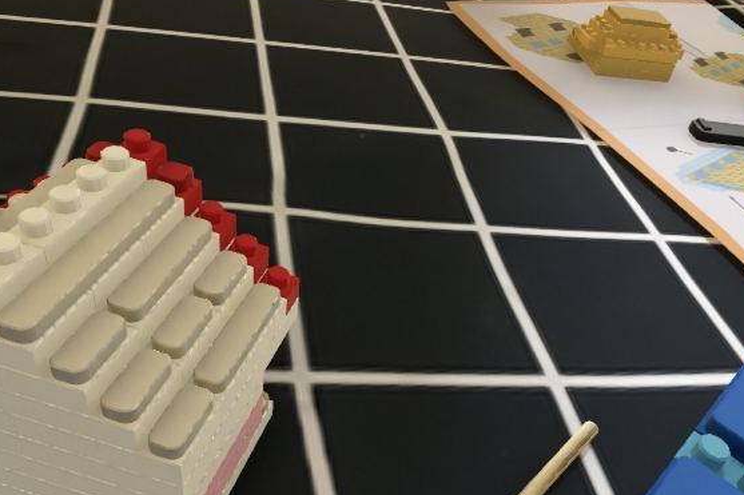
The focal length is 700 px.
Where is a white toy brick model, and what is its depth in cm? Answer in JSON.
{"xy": [7, 351], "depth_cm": 5.4}
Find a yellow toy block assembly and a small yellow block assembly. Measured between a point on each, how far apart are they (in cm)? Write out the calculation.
Yellow toy block assembly: pixel (632, 31), depth ≈ 22.2 cm
Small yellow block assembly: pixel (632, 68), depth ≈ 22.7 cm
Gap across the image ≈ 1.1 cm
Depth gap = 22.7 - 22.2 = 0.5 cm
Distance = sqrt(gap across the image^2 + depth gap^2) = sqrt(1.1^2 + 0.5^2) = 1.2 cm
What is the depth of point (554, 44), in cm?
24.0
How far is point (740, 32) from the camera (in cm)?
29.0
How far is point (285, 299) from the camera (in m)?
0.077
